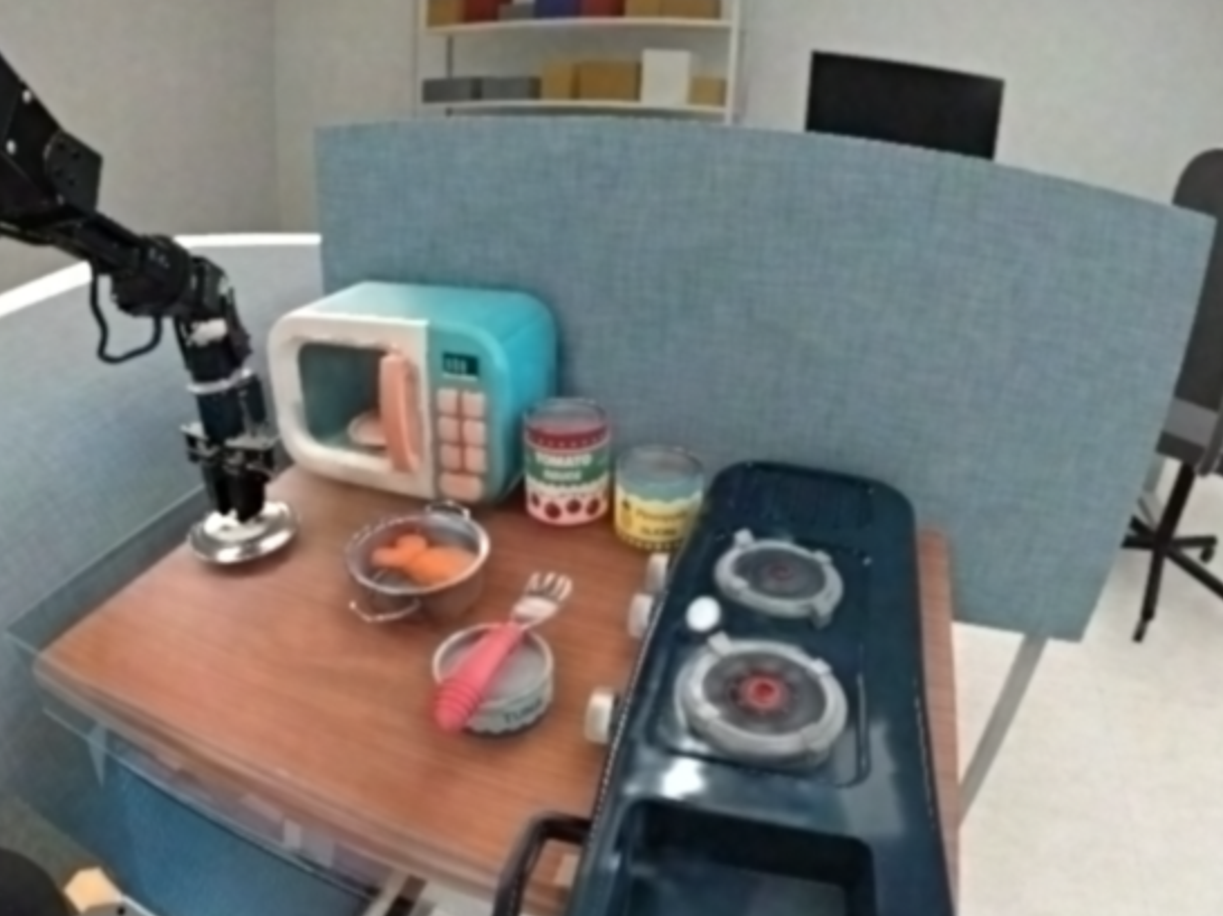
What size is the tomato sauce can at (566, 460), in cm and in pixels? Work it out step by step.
Real size ≈ 10.3 cm
Edge pixels: (566, 399), (566, 528)
Size in the image = 528 − 399 = 129 px
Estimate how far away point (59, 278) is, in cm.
94.1
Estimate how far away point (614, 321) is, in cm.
61.4
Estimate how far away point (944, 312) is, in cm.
54.2
